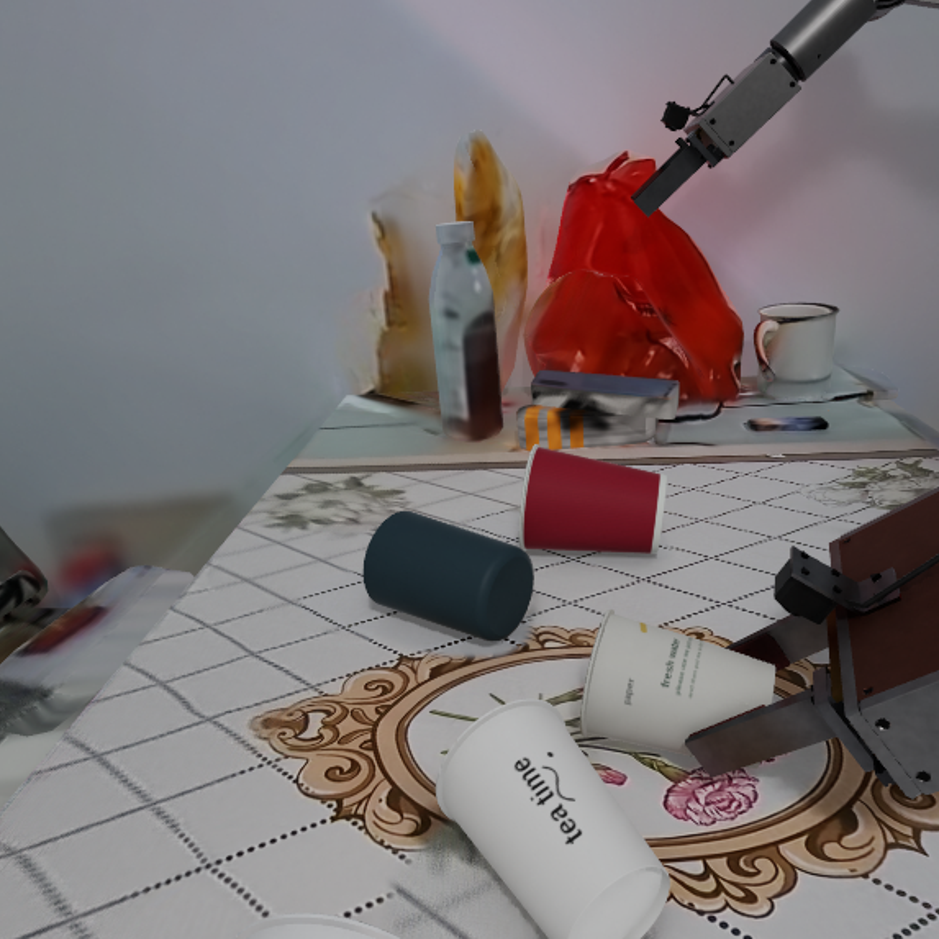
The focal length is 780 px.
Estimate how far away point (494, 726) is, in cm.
34.8
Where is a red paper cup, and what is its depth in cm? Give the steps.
Location: (623, 515)
Edge pixels: (521, 496), (663, 513)
Span in the image = √((663 - 521)² + (513 - 496)²) = 143 px
Real span ≈ 10.7 cm
Depth = focal length · real span / span in the image = 780 · 10.7 / 143 = 58.4 cm
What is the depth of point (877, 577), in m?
0.36
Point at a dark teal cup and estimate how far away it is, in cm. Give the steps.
Location: (405, 561)
Edge pixels: (367, 548), (529, 602)
Span in the image = √((529 - 367)² + (602 - 548)²) = 171 px
Real span ≈ 11.8 cm
Depth = focal length · real span / span in the image = 780 · 11.8 / 171 = 53.8 cm
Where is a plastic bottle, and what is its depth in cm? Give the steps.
Location: (471, 300)
Edge pixels: (457, 242), (472, 440)
Span in the image = √((472 - 457)² + (440 - 242)²) = 199 px
Real span ≈ 22.2 cm
Depth = focal length · real span / span in the image = 780 · 22.2 / 199 = 87.0 cm
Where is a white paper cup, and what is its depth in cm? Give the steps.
Location: (553, 825)
Edge pixels: (495, 871), (611, 793)
Span in the image = √((611 - 495)² + (871 - 793)²) = 140 px
Real span ≈ 5.8 cm
Depth = focal length · real span / span in the image = 780 · 5.8 / 140 = 32.3 cm
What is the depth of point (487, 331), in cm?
87.7
